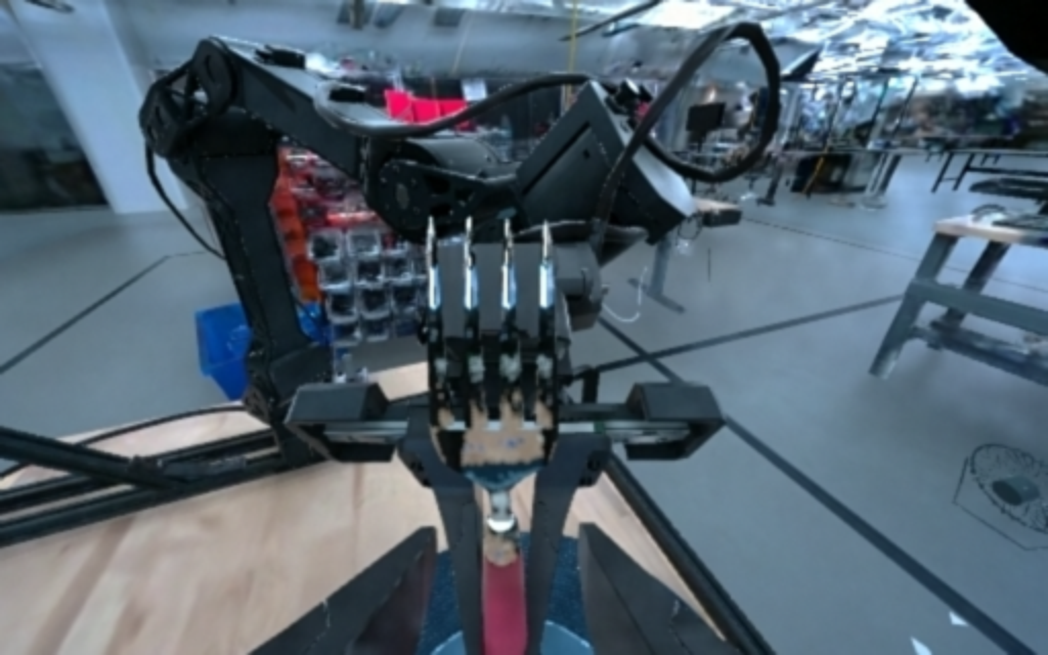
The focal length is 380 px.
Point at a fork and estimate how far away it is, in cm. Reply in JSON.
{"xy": [467, 447], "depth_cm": 7.6}
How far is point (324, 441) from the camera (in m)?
0.170
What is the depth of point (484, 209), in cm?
19.3
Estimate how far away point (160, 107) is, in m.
0.277
